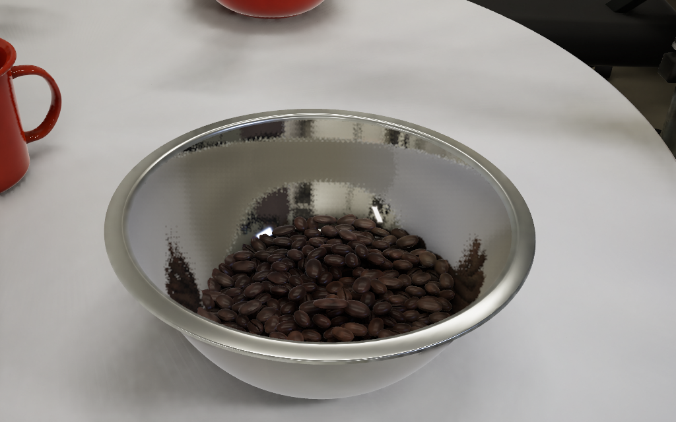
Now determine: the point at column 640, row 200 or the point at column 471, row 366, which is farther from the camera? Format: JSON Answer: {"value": "point at column 640, row 200"}
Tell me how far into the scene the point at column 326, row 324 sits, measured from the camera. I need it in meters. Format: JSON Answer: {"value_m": 0.384}
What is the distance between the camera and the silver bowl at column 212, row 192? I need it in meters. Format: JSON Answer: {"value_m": 0.431}
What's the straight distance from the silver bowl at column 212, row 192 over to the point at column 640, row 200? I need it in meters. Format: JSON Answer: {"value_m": 0.289}
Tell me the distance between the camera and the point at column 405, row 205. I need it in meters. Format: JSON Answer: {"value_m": 0.445}
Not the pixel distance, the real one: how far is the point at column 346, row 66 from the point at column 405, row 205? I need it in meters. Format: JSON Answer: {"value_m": 0.269}
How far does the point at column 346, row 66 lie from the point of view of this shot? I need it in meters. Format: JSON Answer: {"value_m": 0.681}
